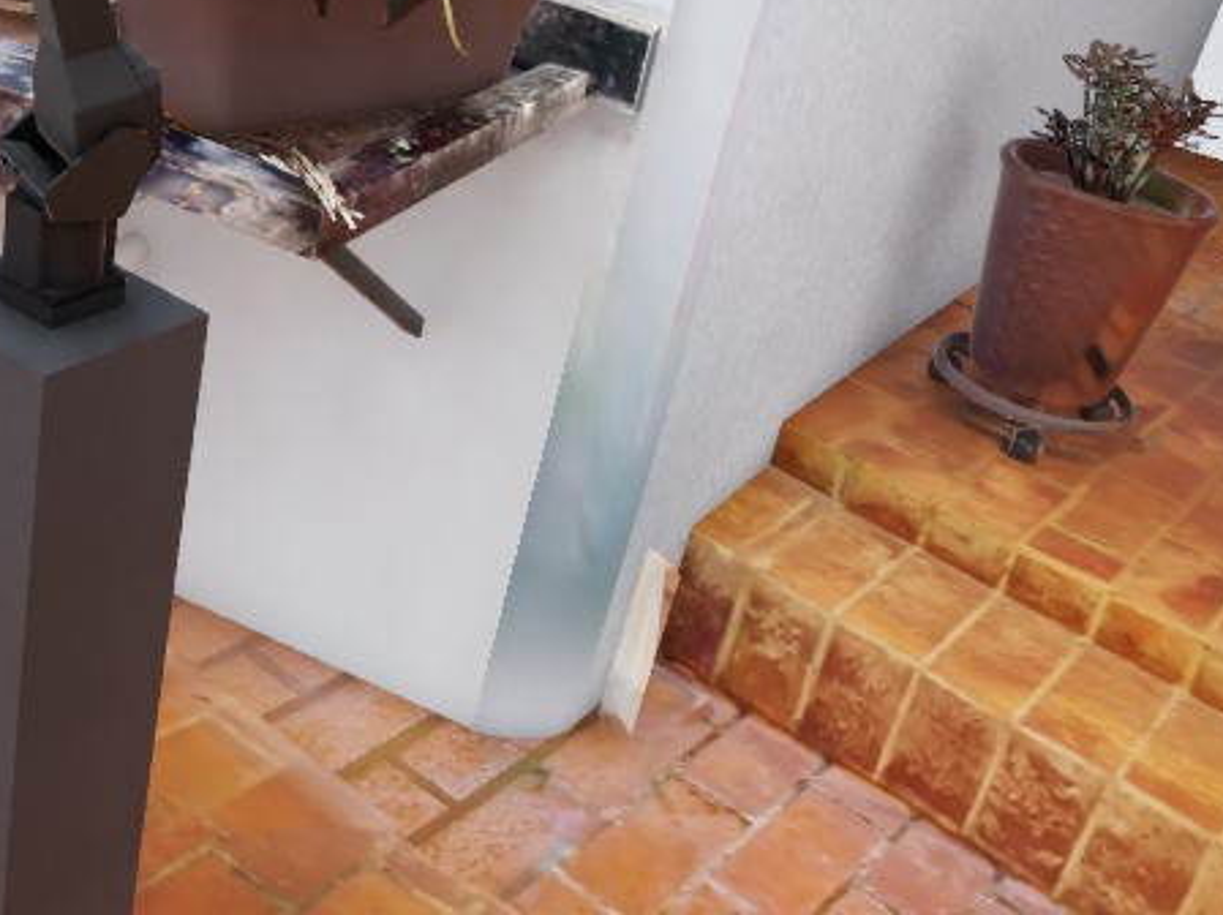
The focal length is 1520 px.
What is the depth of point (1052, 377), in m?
2.374
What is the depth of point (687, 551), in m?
2.172
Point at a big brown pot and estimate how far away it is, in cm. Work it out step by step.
Pixel: (1082, 268)
Edge pixels: (991, 213), (1171, 294)
Size in the image = √((1171 - 991)² + (294 - 213)²) = 197 px
Real size ≈ 29.4 cm
Depth = focal length · real size / size in the image = 1520 · 29.4 / 197 = 226.8 cm
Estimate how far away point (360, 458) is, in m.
1.953
